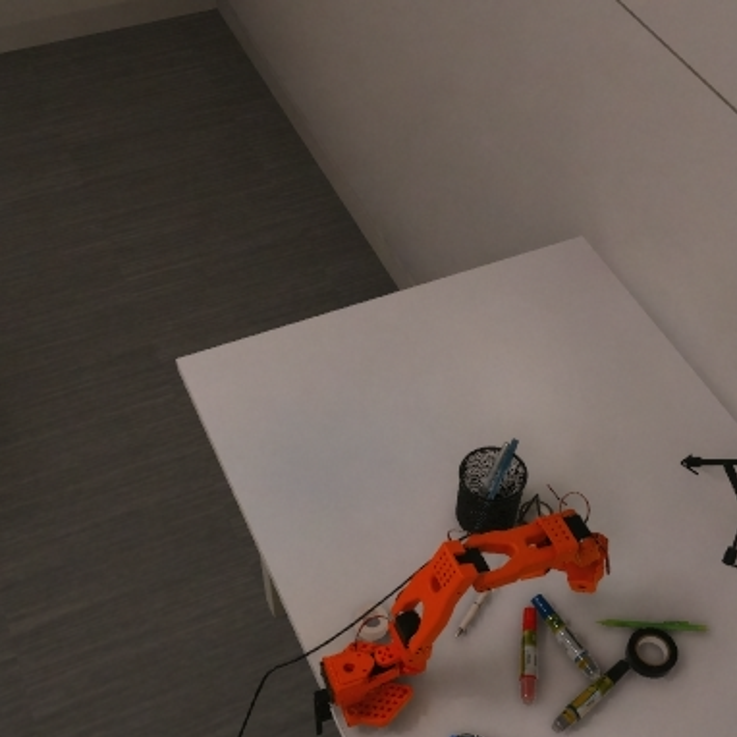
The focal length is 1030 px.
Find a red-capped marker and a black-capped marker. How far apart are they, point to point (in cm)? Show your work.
Red-capped marker: pixel (527, 678), depth ≈ 128.2 cm
Black-capped marker: pixel (591, 699), depth ≈ 126.9 cm
Difference across the image ≈ 8.0 cm
Depth difference = 128.2 - 126.9 = 1.3 cm
Straight-line distance = √(difference across the image² + depth difference²) = √(8.0² + 1.3²) = 8.1 cm
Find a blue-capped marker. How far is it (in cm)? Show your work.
Position in the image: (585, 658)
Edge pixels: (549, 617), (597, 677)
Size in pixels = √((597 - 549)² + (677 - 617)²) = 77 px
Real size ≈ 9.7 cm
Distance from the camera = focal length · real size / size in pixels = 1030 · 9.7 / 77 = 129.8 cm
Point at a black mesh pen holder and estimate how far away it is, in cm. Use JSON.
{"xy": [504, 512], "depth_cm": 137.1}
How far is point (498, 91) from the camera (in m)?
1.913
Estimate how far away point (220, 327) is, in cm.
264.1
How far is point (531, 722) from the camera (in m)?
1.269
